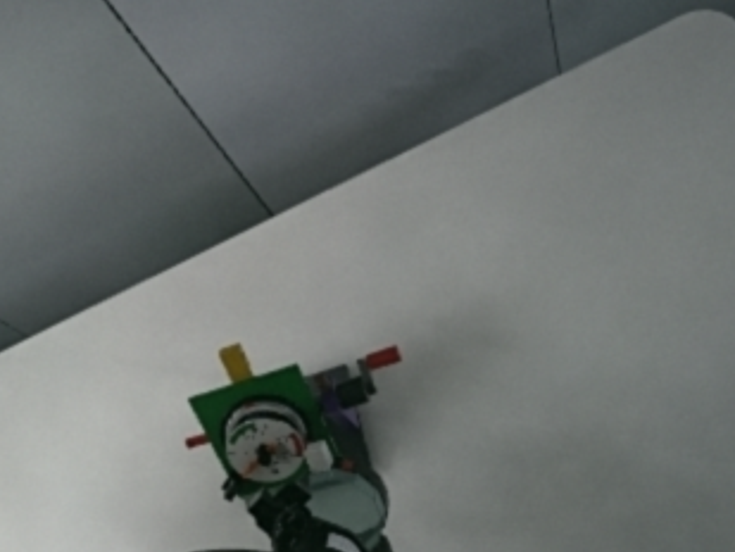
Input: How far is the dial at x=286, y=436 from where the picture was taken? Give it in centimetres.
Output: approximately 103.3 cm
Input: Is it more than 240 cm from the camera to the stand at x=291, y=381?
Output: no
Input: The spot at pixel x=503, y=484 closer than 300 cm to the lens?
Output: yes
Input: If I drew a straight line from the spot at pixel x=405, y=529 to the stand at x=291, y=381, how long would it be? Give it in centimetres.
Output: approximately 20.1 cm
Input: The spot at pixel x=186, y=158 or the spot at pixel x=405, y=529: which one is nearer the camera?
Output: the spot at pixel x=405, y=529
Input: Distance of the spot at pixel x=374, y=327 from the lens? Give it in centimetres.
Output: approximately 118.2 cm
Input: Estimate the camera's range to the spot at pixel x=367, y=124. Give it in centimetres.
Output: approximately 137.2 cm
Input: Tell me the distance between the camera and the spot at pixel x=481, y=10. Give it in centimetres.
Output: approximately 126.4 cm
